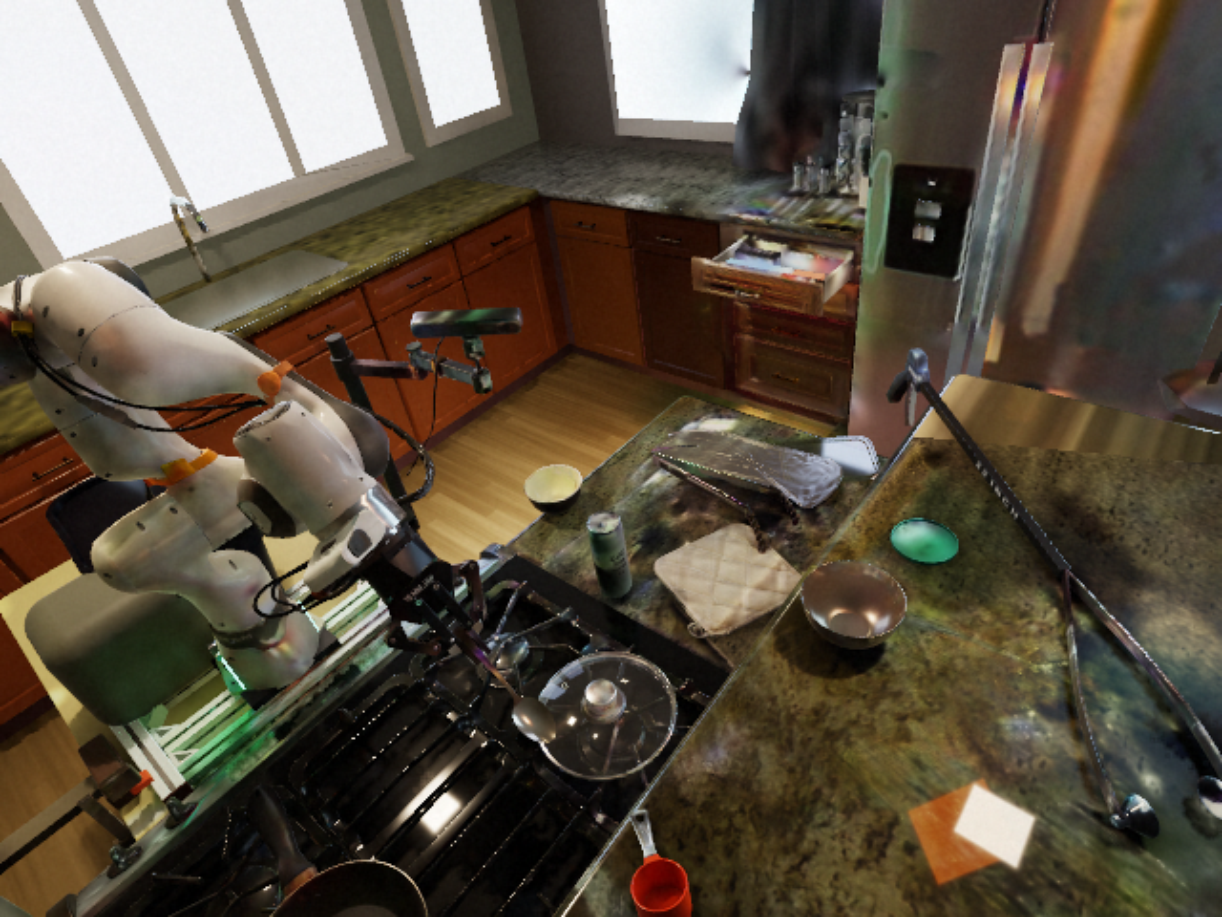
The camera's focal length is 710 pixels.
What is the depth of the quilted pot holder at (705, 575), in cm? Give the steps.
Physical size ≈ 19.5 cm
Edges: (679, 603), (777, 554)
Apparent size = √((777 - 679)² + (603 - 554)²) = 110 px
Distance = focal length · physical size / apparent size = 710 · 19.5 / 110 = 125.9 cm
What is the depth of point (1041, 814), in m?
0.69
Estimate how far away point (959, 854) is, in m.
0.67
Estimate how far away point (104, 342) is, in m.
0.77
